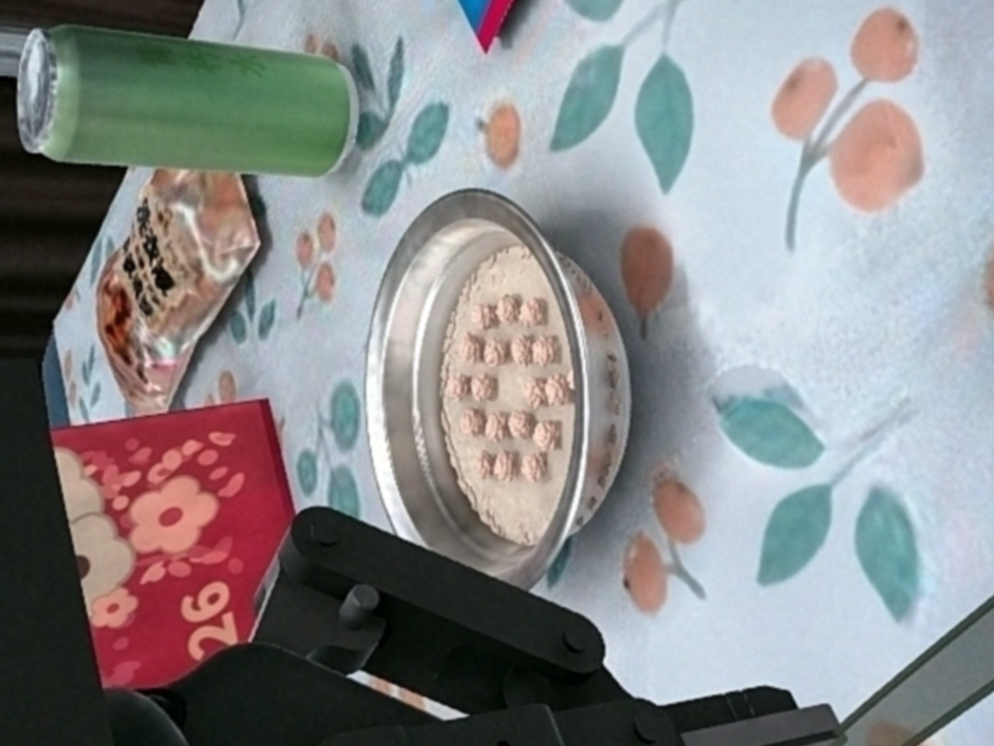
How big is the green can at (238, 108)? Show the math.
Real size ≈ 14.1 cm
Opposite edges: (17, 88), (358, 119)
Apparent size = √((358 - 17)² + (119 - 88)²) = 342 px
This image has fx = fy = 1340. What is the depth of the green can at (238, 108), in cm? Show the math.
Depth = focal length · real size / apparent size = 1340 · 14.1 / 342 = 55.2 cm
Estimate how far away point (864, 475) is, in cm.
34.9
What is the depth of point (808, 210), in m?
0.368
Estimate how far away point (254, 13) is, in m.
0.689
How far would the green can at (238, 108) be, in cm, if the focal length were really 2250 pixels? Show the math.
Depth = focal length · real size / apparent size = 2250 · 14.1 / 342 = 92.8 cm
